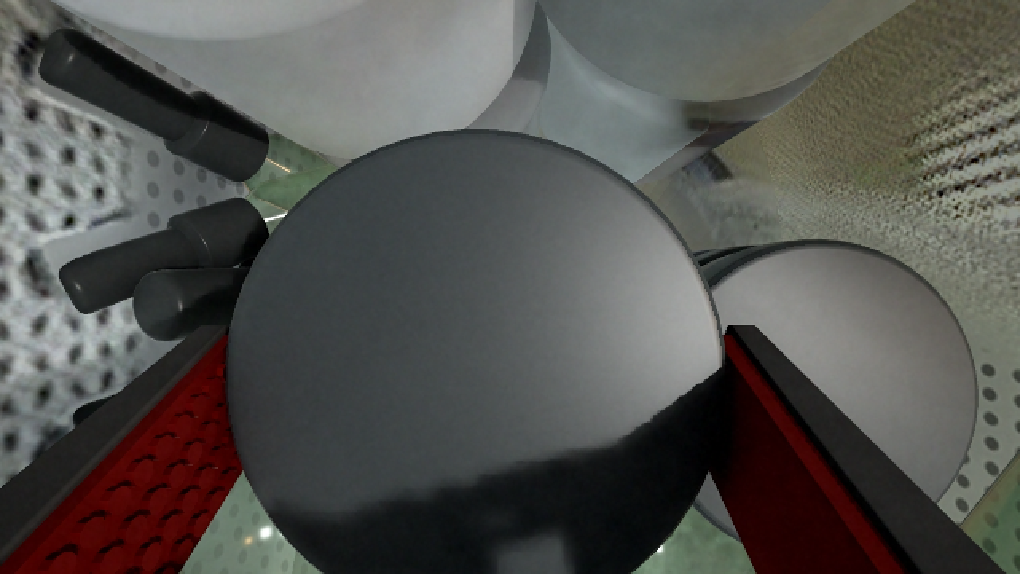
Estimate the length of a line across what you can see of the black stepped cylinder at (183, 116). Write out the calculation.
Physical size ~ 2.0 cm
Edge pixels: (166, 149), (198, 91)
Apparent size = sqrt((198 - 166)**2 + (149 - 91)**2) = 66 px
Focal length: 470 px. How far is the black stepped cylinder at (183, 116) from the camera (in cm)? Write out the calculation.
Distance from the camera = focal length * physical size / apparent size = 470 * 2.0 / 66 = 14.2 cm
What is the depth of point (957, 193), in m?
0.163
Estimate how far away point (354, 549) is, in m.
0.073
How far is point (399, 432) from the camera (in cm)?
7.2
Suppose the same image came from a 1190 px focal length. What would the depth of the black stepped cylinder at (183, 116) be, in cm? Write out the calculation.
Distance from the camera = focal length * physical size / apparent size = 1190 * 2.0 / 66 = 36.1 cm
